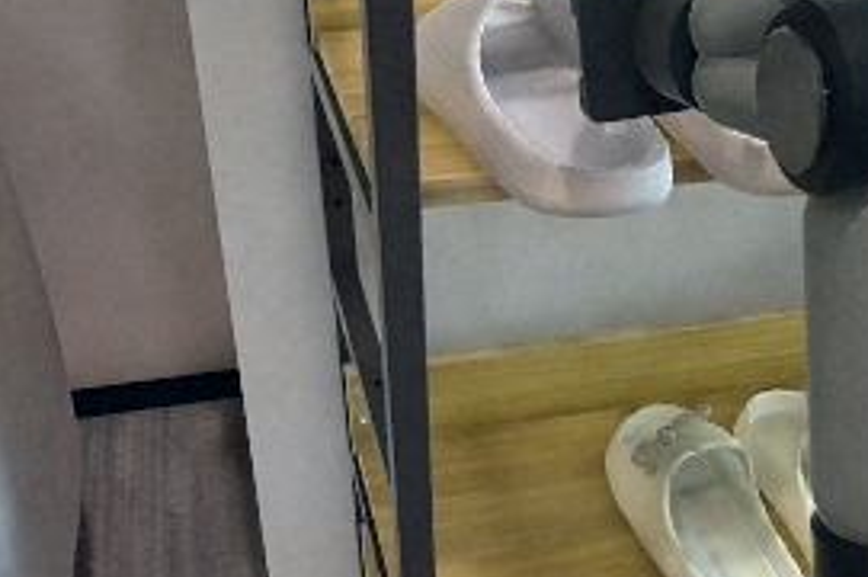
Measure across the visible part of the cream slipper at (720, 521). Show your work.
Physical size: about 9.7 cm
Edge pixels: (650, 557), (761, 502)
Size in the image = sqrt((761 - 650)^2 + (557 - 502)^2) = 124 px
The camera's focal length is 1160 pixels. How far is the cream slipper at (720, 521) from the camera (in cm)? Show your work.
Distance from the camera = focal length * physical size / size in the image = 1160 * 9.7 / 124 = 90.7 cm
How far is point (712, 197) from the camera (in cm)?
102.1
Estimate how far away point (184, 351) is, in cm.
174.1
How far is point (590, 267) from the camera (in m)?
1.030
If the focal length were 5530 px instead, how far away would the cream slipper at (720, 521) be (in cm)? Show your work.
Distance from the camera = focal length * physical size / size in the image = 5530 * 9.7 / 124 = 432.6 cm
